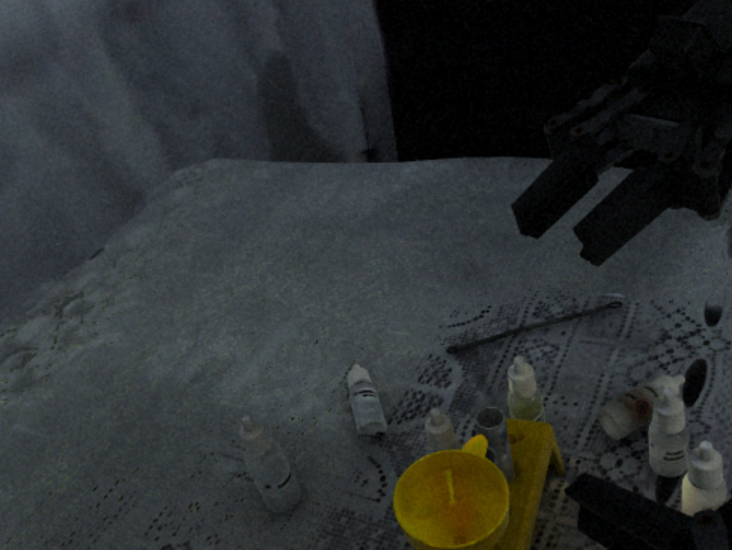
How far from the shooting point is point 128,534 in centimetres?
55.6

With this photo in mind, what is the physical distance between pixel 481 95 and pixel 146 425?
0.57 metres

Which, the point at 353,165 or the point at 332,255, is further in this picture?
the point at 353,165

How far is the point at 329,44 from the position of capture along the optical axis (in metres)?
1.53

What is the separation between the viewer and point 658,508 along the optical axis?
0.28 metres

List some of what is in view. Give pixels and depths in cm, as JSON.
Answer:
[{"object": "yellow funnel", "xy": [469, 501], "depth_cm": 37.3}, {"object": "white dropper bottle", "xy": [667, 464], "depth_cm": 48.4}]

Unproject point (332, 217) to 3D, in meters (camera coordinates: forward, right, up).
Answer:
(0.855, -0.038, 0.063)

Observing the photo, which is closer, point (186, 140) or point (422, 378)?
point (422, 378)

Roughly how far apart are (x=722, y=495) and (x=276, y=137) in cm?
112.7

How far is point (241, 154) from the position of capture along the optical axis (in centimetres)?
133.6

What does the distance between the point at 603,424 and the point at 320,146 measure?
3.586ft

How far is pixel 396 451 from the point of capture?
0.56m

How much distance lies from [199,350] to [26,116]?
18.46 inches

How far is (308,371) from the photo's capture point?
2.153ft

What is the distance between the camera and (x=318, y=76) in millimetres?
1526

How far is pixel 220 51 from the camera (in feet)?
4.12

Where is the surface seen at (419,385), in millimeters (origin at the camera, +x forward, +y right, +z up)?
(612, 42, -87)

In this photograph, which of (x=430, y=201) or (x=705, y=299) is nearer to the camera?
(x=705, y=299)
